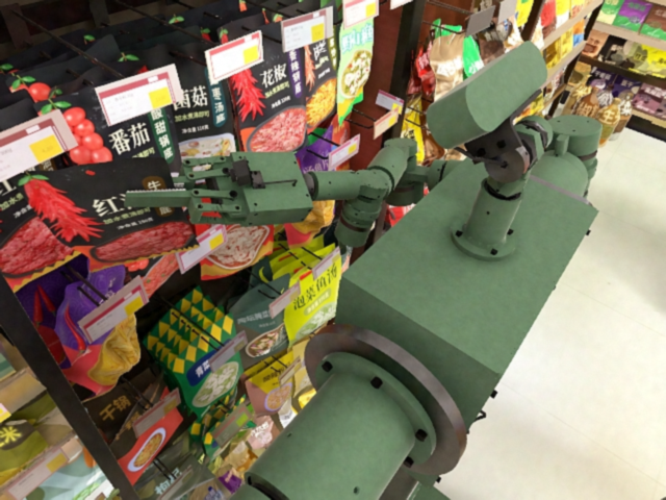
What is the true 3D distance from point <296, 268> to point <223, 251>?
25.5 cm

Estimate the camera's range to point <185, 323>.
108.5 cm

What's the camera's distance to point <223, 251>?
104.9 cm

